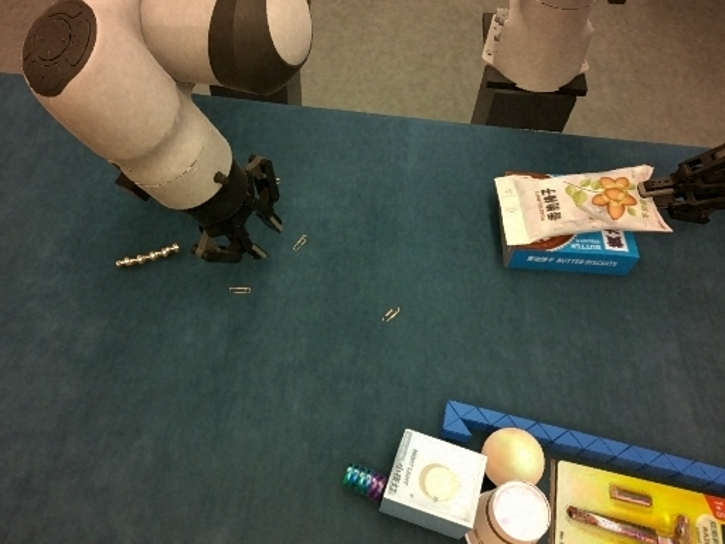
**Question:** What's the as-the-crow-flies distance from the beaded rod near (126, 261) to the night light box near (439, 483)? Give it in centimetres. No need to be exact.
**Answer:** 48 cm

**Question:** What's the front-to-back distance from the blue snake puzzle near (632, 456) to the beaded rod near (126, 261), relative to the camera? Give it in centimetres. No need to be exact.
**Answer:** 12 cm

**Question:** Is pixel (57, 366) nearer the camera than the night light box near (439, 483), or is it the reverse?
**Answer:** the night light box near (439, 483)

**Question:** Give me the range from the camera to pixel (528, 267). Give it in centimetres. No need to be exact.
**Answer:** 76 cm

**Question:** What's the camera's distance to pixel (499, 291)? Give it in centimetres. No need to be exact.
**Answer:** 74 cm

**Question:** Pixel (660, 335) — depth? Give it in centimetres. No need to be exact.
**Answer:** 71 cm

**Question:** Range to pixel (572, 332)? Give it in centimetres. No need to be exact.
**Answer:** 71 cm

